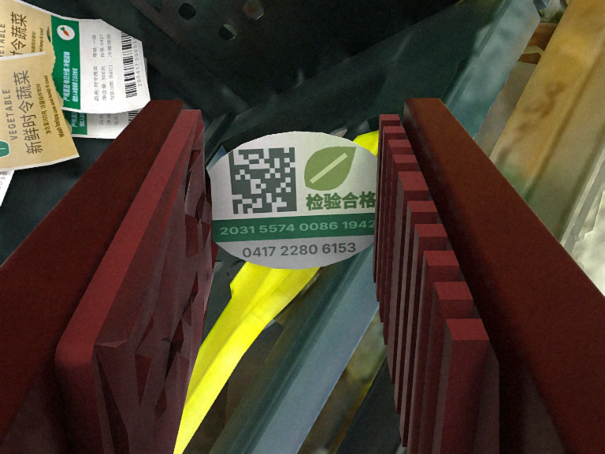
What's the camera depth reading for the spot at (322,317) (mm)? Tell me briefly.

Its depth is about 171 mm.

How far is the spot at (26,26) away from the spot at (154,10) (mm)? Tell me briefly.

87 mm or so.

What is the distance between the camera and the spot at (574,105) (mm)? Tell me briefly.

Roughly 349 mm from the viewpoint.

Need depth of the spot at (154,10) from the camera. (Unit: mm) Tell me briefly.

It's roughly 373 mm from the lens.

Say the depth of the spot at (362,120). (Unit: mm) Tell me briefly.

About 270 mm from the camera.

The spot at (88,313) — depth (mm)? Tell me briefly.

It's roughly 39 mm from the lens.

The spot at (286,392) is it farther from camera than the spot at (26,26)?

no

